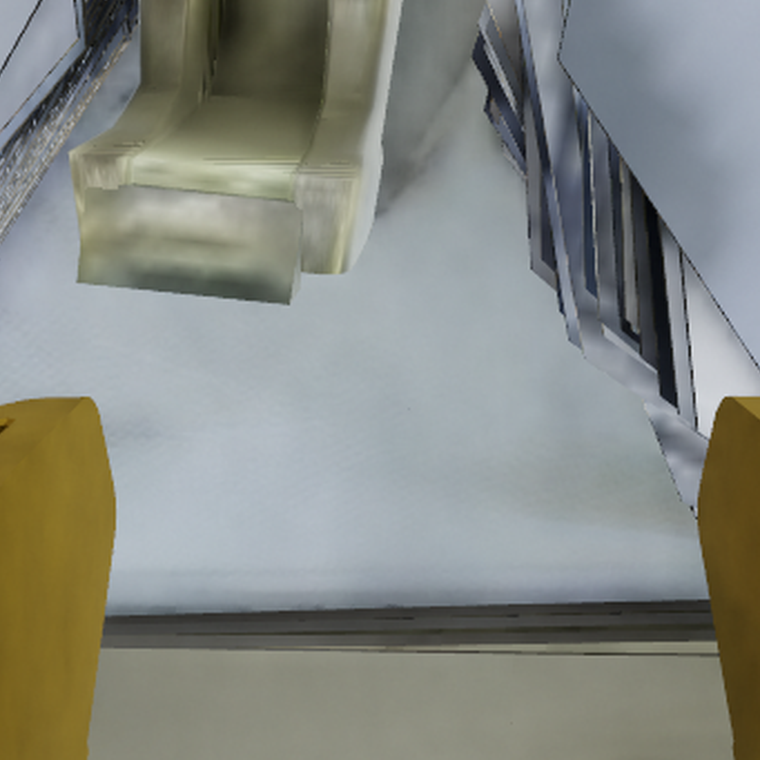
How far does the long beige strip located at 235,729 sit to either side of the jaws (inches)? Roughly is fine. left 2
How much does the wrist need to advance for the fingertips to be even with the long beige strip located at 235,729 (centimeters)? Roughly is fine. 14
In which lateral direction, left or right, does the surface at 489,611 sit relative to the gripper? right
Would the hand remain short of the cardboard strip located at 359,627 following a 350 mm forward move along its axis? No.
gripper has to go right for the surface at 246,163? No.
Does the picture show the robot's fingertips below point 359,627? No.
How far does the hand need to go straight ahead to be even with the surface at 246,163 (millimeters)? 122
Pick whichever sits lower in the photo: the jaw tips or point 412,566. Point 412,566.
